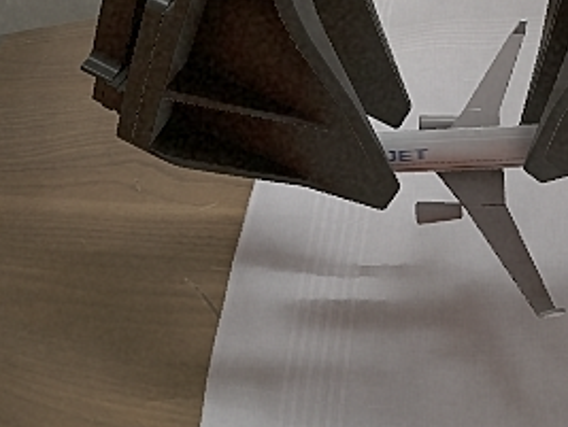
Input: How much distance lies between the surface at (364, 262) and the surface at (215, 56), point to point? Report lengths in cm. Digits only.
Output: 16.8
Input: Need depth of the surface at (543, 340) from the camera. Report lengths in cm. Digits only.
Output: 24.1
Input: Measure the straight-line distance from the surface at (543, 340) to the surface at (439, 28). Report lengths in cm. Digits only.
Output: 22.7
Input: Depth to the surface at (60, 294), please. Report lengths in cm. Digits only.
Output: 35.5
Input: Can you measure the surface at (60, 294) to the surface at (337, 128)? Report lengths in cm. Digits only.
Output: 26.1
Input: What distance is the surface at (439, 28) from the camera at? Report lengths in cm. Digits only.
Output: 36.8
Input: Which is further off, the surface at (215, 56) or the surface at (364, 262)?
Output: surface at (364, 262)
